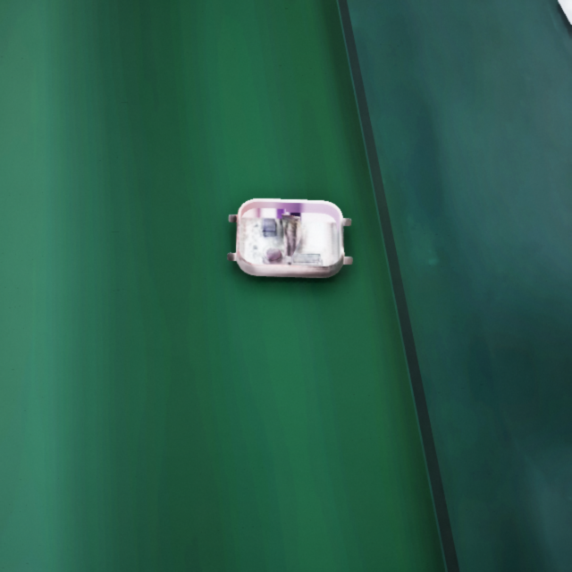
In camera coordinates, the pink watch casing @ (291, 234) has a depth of 63.3 cm.
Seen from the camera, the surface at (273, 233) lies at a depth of 64.1 cm.
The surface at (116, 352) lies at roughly 60.2 cm from the camera.
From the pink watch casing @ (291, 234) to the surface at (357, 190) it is 4.9 cm.
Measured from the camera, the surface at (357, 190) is 66.6 cm away.
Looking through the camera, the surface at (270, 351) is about 60.6 cm away.
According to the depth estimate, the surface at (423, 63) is 72.3 cm from the camera.
